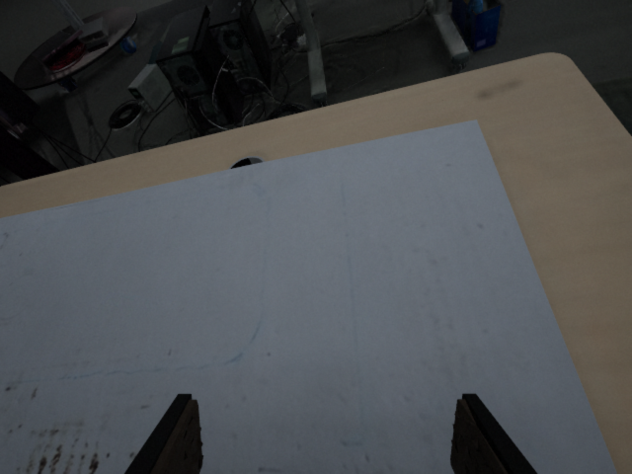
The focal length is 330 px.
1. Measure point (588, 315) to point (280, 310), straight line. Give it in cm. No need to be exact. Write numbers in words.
Twenty-one centimetres
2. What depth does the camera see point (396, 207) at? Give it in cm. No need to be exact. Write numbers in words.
Twenty-eight centimetres
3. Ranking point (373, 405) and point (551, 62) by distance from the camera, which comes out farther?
Point (551, 62)
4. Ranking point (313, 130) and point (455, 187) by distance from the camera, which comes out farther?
Point (313, 130)
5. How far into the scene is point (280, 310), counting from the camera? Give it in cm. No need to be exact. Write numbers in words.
Twenty-six centimetres
